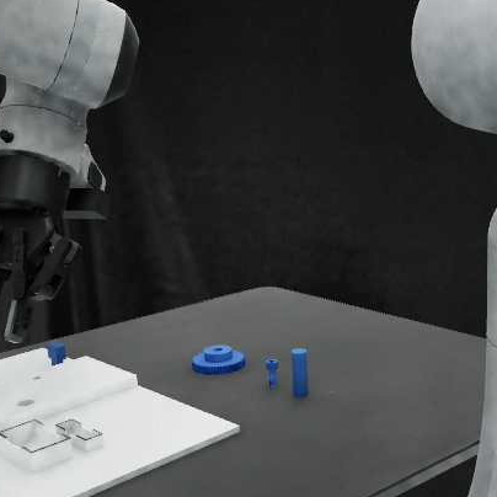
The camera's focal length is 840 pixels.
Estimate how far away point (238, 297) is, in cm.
129.1
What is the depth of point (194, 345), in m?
1.072
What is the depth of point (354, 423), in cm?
81.1
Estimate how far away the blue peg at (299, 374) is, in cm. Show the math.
Physical size: about 5.3 cm
Opposite edges: (298, 348), (300, 398)
Apparent size = sqrt((300 - 298)^2 + (398 - 348)^2) = 50 px
Distance = focal length * physical size / apparent size = 840 * 5.3 / 50 = 89.0 cm
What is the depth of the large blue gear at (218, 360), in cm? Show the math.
Physical size: about 6.3 cm
Opposite edges: (191, 360), (244, 360)
Apparent size = 244 - 191 = 53 px
Distance = focal length * physical size / apparent size = 840 * 6.3 / 53 = 99.8 cm
